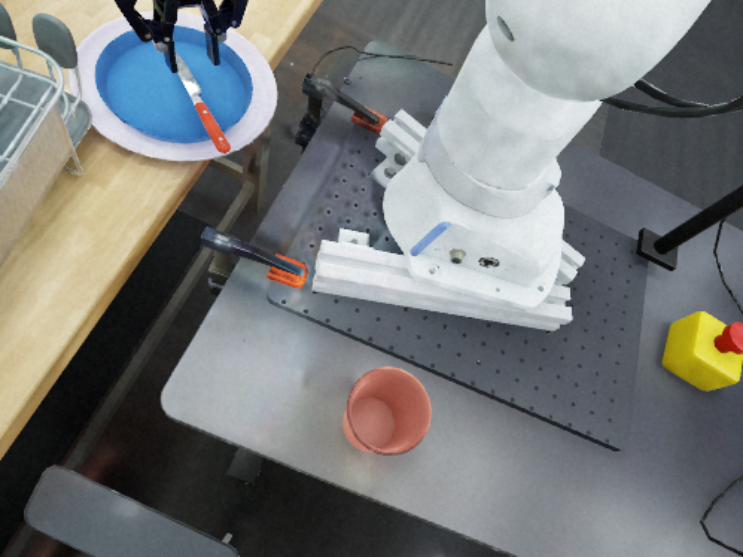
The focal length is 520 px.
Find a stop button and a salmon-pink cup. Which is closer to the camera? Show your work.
Stop button: pixel (688, 341), depth ≈ 65.8 cm
Salmon-pink cup: pixel (375, 425), depth ≈ 54.3 cm
Comparison: 54.3 < 65.8
Answer: salmon-pink cup
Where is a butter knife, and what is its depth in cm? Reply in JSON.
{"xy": [218, 137], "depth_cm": 63.0}
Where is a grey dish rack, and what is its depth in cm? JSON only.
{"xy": [5, 161], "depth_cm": 55.5}
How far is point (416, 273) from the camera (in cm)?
55.0
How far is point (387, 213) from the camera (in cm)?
56.9
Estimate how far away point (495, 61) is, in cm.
38.2
